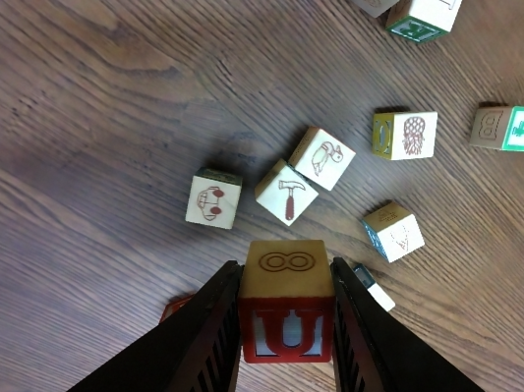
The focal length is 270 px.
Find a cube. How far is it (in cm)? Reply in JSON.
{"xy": [287, 301], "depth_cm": 7.9}
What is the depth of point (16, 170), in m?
0.17
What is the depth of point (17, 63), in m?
0.16
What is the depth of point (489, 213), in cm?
24.0
